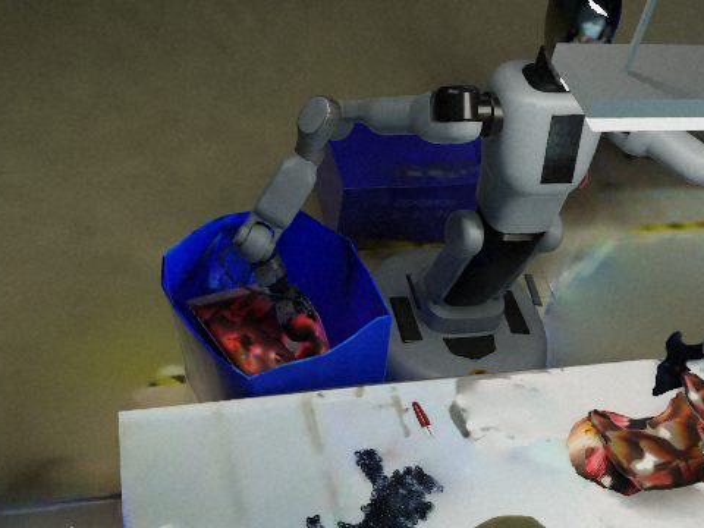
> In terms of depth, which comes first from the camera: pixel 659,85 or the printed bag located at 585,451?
pixel 659,85
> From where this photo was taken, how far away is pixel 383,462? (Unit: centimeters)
189
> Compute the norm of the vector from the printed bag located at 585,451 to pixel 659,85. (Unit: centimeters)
101
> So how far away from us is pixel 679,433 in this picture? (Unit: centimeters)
194
